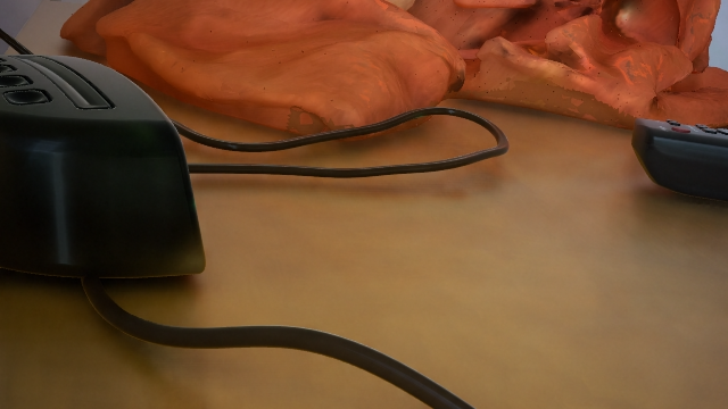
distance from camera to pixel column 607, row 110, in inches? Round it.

24 in

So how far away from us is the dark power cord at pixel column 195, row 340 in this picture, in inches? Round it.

9 in

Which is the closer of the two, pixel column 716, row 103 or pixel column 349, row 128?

pixel column 349, row 128

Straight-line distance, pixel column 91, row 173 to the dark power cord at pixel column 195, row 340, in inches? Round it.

2 in

